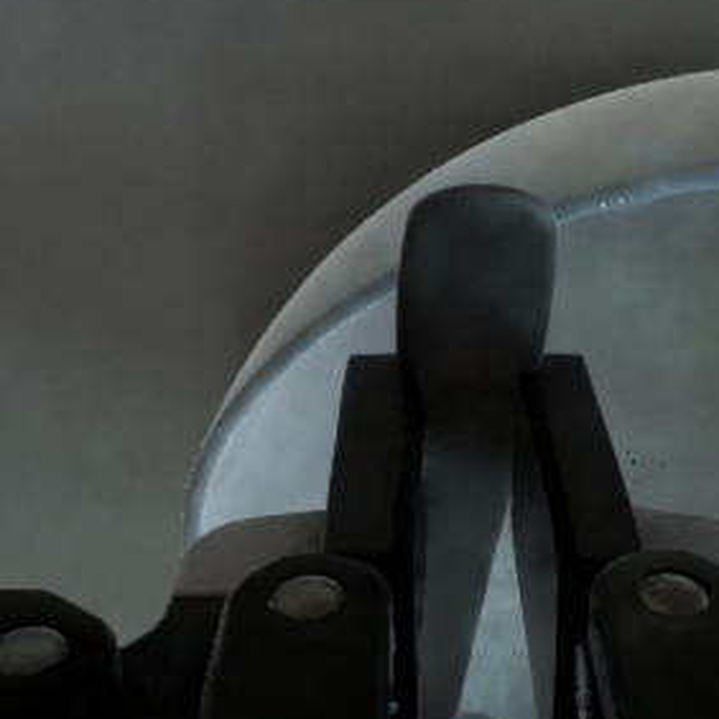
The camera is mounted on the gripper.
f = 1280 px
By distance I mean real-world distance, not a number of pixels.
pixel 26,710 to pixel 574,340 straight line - 15.7 cm
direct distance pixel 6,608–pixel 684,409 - 17.1 cm
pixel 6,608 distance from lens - 9.1 cm
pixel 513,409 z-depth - 13.2 cm
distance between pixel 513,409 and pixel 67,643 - 5.7 cm
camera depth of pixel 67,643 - 8.8 cm
